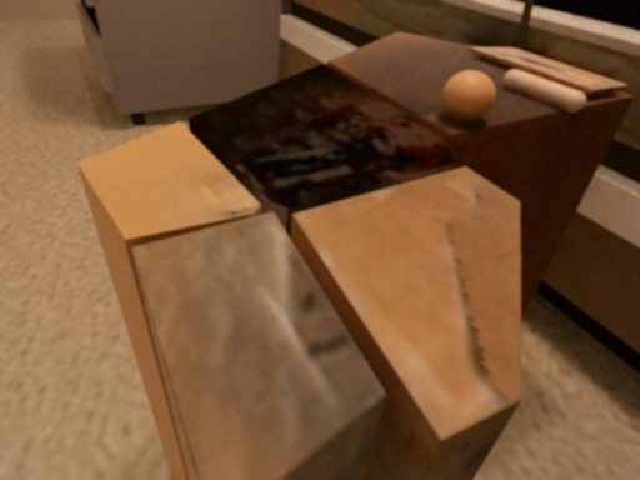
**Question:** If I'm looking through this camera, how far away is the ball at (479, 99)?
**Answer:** 0.385m

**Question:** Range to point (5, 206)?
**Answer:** 1.031m

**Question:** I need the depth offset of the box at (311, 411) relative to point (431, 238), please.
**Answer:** -0.094m

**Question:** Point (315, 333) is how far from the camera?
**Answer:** 0.197m

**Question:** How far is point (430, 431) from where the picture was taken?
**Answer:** 0.166m

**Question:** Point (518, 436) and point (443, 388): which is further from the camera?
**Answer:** Point (518, 436)

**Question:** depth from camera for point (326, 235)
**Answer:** 0.255m

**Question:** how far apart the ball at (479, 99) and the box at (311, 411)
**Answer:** 0.324m

